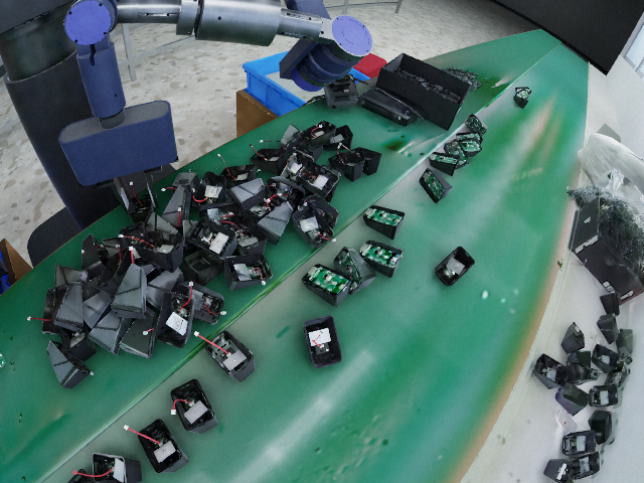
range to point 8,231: 1.172 metres
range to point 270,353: 0.425 metres
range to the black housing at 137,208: 0.505 metres
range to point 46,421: 0.292 metres
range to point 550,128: 1.007 metres
